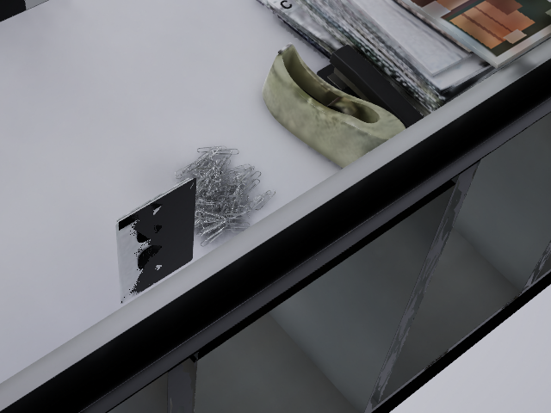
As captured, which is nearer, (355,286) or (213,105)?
(213,105)

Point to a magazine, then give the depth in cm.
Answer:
[467,72], 110.4 cm

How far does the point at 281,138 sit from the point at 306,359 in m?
0.753

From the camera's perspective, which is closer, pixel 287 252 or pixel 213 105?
pixel 287 252

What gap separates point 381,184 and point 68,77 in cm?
39.1

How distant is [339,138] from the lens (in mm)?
1091

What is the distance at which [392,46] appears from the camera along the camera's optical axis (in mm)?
1117

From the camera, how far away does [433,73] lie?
1.092 metres

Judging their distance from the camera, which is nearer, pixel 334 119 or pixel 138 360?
pixel 138 360

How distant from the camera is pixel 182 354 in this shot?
3.247 ft

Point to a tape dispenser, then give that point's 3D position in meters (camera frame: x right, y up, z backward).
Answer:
(342,138), at (0.073, 0.075, -1.088)

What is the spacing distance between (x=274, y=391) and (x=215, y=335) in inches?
30.17

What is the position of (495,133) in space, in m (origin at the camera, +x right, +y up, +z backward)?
(0.257, 0.085, -1.165)

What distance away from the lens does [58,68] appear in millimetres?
1163

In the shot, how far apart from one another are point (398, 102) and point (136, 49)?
1.052ft

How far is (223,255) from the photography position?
0.920m

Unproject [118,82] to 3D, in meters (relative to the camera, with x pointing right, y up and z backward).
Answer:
(-0.182, 0.144, -1.159)

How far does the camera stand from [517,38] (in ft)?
3.666

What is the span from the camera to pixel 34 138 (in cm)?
109.9
